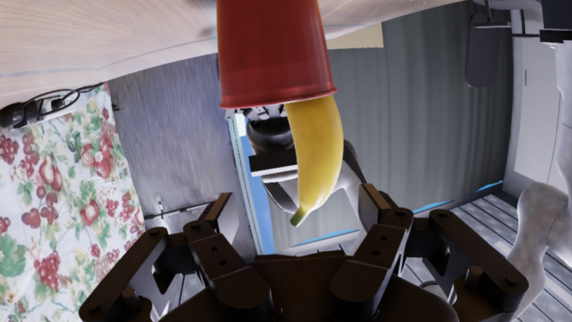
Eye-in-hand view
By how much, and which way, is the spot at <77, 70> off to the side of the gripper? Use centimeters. 31.0 centimeters to the left.
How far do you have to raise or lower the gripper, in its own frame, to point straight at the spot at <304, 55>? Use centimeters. 8.6 centimeters up.
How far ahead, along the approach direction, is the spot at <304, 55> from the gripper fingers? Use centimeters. About 2.9 centimeters.
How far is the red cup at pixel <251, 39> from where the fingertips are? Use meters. About 0.103 meters.
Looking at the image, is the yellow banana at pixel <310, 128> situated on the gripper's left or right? Right.
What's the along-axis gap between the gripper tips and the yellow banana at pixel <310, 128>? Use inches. About 1.4 inches.
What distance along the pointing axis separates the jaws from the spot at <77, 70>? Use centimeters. About 16.1 centimeters.
